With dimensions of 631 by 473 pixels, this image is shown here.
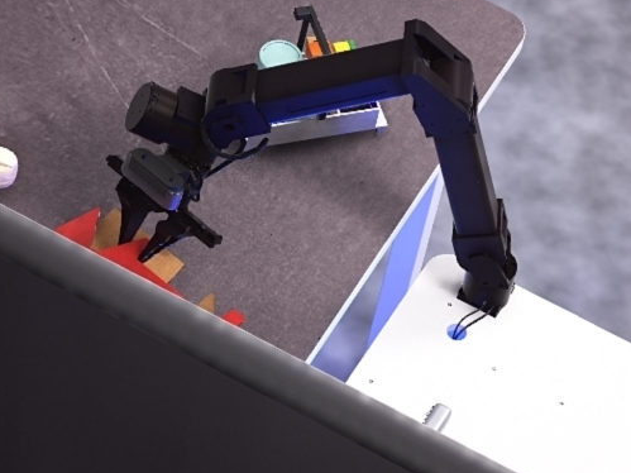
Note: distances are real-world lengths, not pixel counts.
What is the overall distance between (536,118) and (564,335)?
1.255 m

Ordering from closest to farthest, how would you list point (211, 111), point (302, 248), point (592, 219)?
point (211, 111)
point (302, 248)
point (592, 219)

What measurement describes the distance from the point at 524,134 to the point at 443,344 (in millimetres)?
1271

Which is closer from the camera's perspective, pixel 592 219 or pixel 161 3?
pixel 161 3

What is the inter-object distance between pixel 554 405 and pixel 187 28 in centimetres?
71.4

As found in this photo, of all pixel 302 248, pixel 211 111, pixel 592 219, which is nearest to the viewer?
pixel 211 111

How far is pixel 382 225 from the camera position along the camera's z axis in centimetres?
446.9

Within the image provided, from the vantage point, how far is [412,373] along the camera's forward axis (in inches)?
170.75

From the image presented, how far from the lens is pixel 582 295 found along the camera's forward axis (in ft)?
17.775

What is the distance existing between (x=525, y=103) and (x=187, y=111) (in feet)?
5.026

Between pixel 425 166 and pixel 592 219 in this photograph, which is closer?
pixel 425 166

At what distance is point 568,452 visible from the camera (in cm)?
429.8

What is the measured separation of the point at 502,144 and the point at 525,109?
0.085 m

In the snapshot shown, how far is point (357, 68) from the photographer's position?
4.103 metres

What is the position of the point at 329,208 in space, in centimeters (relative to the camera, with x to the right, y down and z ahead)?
(1.7, -3.5, 447.5)

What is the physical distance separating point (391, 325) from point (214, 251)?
0.237 metres

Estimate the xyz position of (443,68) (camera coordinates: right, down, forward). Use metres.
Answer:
(0.147, -0.193, 4.130)

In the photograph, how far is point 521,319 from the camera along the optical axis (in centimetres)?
441.0

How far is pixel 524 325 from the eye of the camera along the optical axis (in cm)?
440.5

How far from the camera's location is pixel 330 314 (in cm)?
437.4

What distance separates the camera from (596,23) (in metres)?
5.761

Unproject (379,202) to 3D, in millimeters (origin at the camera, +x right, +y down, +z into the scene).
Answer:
(81, -42, 4491)
